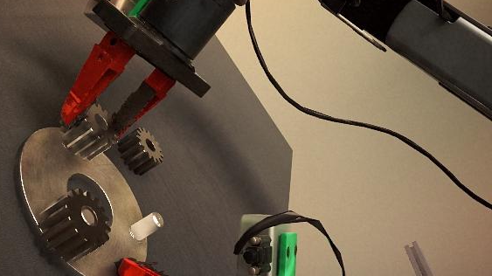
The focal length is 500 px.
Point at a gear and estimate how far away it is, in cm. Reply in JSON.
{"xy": [73, 228], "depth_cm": 31.7}
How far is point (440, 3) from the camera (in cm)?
53.9
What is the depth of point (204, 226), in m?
0.57
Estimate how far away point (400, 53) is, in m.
0.59
